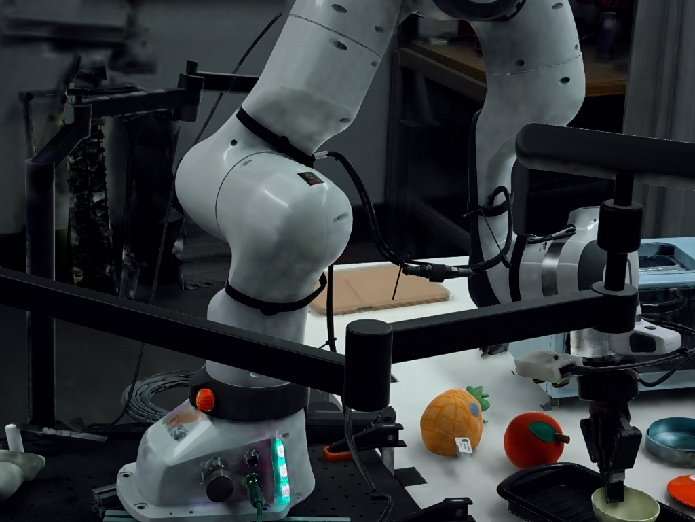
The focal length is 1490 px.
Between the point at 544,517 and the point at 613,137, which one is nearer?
the point at 613,137

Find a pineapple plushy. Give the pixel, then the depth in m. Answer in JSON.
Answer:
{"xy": [449, 416], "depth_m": 2.005}

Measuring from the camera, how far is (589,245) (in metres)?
1.717

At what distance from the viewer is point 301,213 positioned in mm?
1496

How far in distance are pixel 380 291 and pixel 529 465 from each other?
0.712 meters

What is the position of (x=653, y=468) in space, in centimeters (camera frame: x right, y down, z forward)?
(41.3, 28.0, 202.0)

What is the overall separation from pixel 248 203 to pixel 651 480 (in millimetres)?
766

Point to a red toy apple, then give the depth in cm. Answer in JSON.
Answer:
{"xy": [527, 429], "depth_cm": 196.5}

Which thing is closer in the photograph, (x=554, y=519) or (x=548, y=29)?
(x=548, y=29)

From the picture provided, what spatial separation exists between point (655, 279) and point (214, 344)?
3.752ft

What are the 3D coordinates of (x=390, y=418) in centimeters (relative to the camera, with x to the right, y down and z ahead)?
(5.5, 20.2, 192.3)

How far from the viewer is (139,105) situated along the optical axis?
1.944 m

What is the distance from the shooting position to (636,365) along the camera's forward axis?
1699 millimetres

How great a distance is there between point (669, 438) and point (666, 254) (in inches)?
13.09

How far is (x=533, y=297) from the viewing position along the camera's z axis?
5.703ft

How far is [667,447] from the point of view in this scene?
6.647 feet

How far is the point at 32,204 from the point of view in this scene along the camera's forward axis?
5.977 ft

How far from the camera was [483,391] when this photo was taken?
2.251 meters

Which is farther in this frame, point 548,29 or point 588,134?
point 548,29
